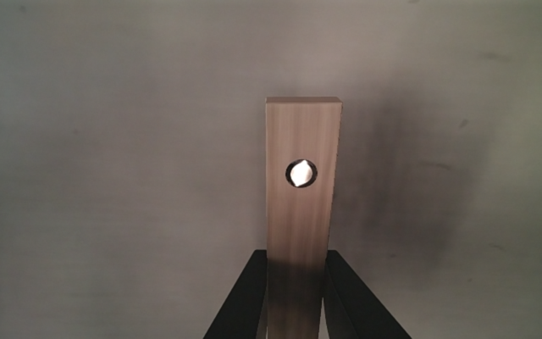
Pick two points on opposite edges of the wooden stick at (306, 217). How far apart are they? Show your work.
Physical size ≈ 1.7 cm
Edges: (266, 217), (331, 217)
Apparent size = 331 - 266 = 65 px
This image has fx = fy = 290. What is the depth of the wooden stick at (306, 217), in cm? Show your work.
Distance from the camera = focal length · physical size / apparent size = 290 · 1.7 / 65 = 7.6 cm
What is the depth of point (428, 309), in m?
0.15
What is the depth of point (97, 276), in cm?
13.5
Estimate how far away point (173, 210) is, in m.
0.12
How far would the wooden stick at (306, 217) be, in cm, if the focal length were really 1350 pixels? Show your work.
Distance from the camera = focal length · physical size / apparent size = 1350 · 1.7 / 65 = 35.3 cm
